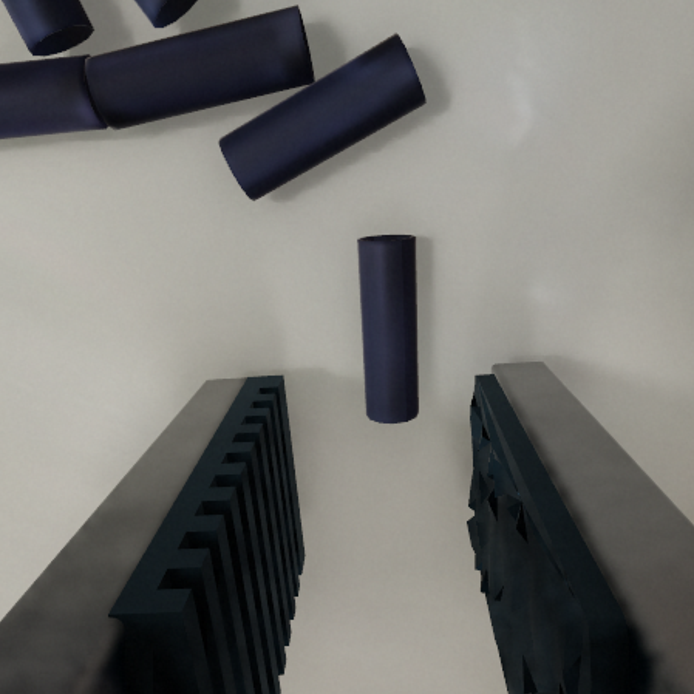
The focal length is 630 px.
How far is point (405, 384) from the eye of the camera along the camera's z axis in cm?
7.1

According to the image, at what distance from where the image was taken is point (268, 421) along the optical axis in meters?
0.06

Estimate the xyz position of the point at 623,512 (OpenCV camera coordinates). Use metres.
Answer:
(0.018, 0.011, 0.039)

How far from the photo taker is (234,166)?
65 millimetres

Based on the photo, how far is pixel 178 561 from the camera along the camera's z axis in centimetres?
3.7

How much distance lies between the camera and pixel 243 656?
4.4 centimetres

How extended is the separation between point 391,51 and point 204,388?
0.04 m

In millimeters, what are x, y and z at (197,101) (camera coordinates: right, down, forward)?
(-14, -23, 65)

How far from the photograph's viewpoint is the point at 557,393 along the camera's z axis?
60 millimetres

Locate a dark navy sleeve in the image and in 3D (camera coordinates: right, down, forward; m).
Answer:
(379, 280), at (0.003, -0.006, 0.068)

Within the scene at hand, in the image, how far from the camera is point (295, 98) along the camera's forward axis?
6.4 cm

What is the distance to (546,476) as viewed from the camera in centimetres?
4.5

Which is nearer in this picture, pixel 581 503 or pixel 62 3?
pixel 581 503

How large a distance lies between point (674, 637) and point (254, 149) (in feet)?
0.18
